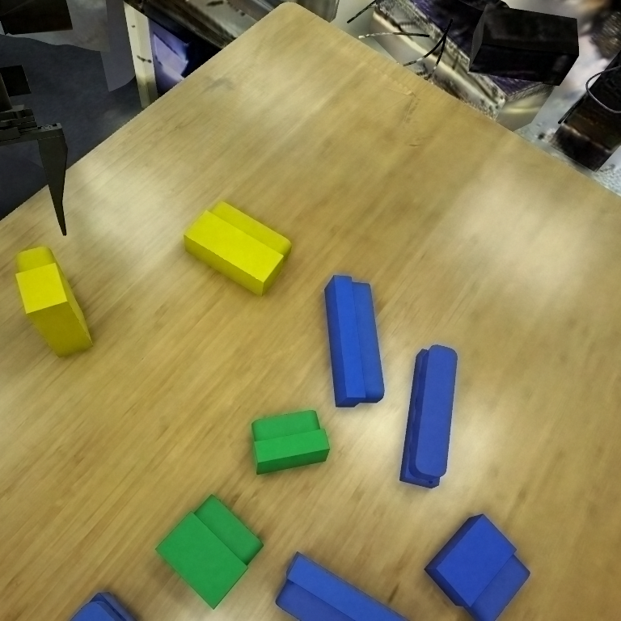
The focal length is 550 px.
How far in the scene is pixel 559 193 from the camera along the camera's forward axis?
0.689 m

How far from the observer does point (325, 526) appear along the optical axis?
48.0cm

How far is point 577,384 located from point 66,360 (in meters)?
0.508

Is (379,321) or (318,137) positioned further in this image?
(318,137)

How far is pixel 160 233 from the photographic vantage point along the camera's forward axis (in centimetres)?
58.6

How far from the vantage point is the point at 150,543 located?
456mm

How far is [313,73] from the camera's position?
72.3cm

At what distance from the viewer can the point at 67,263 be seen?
556 millimetres

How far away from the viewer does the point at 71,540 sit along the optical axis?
0.449m

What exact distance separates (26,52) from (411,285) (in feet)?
5.467

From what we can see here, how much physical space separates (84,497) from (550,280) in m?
0.526

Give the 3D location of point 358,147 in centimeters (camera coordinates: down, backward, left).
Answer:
(-19.9, -67.7, -5.9)

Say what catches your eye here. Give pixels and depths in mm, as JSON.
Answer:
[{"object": "green block", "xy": [215, 537], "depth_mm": 435}, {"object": "small blue block", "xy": [481, 588], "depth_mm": 445}, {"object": "yellow block", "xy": [50, 284], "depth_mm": 441}, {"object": "long blue block", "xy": [434, 428], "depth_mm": 491}]

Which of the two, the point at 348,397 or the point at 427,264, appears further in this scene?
the point at 427,264

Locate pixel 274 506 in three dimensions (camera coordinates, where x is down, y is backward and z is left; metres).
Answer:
(0.171, -0.481, 0.031)

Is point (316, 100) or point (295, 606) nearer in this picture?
point (295, 606)

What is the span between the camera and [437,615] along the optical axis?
461mm

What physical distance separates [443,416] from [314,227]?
0.823ft
